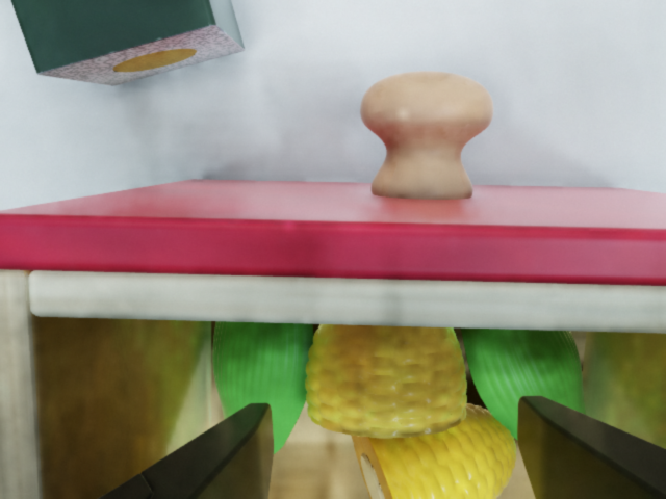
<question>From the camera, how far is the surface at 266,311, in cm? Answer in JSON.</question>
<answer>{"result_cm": 6}</answer>
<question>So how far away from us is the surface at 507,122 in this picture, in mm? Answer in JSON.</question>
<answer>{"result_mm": 144}</answer>
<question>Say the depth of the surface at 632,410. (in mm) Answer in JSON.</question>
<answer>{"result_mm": 127}</answer>
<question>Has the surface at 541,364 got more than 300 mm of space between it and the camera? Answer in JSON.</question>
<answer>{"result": false}</answer>
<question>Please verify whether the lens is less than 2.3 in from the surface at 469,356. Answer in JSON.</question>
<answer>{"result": false}</answer>
